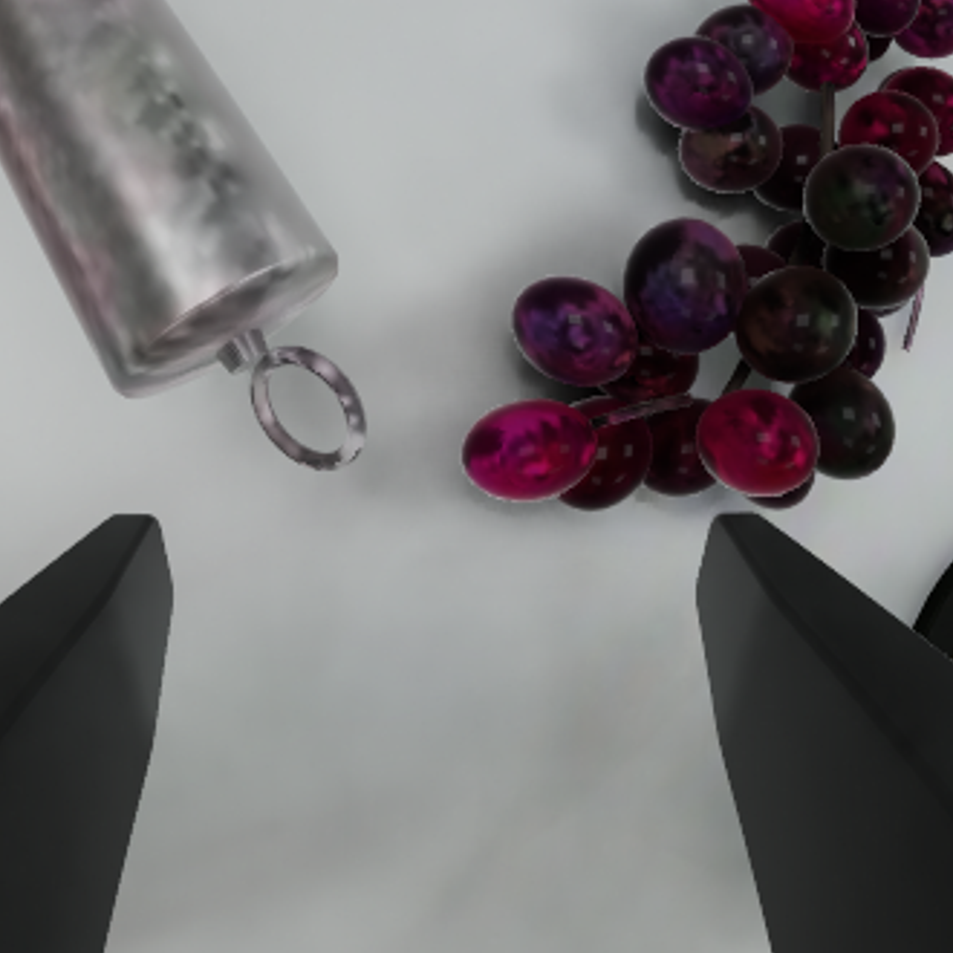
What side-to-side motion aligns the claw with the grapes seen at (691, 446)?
right by 4.5 centimetres
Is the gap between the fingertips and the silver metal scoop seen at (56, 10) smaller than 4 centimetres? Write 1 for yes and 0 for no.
0
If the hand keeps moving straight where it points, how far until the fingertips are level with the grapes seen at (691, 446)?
6.1 centimetres
